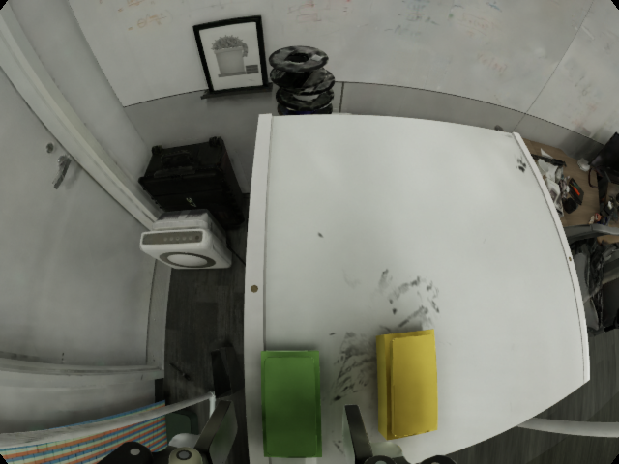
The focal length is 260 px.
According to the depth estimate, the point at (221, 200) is 1417 mm from the camera.
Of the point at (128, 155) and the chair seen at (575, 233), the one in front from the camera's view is the chair seen at (575, 233).
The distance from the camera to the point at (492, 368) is 139 mm.
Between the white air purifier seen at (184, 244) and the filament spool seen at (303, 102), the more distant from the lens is the white air purifier.
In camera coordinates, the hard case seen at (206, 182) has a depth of 1260 mm.
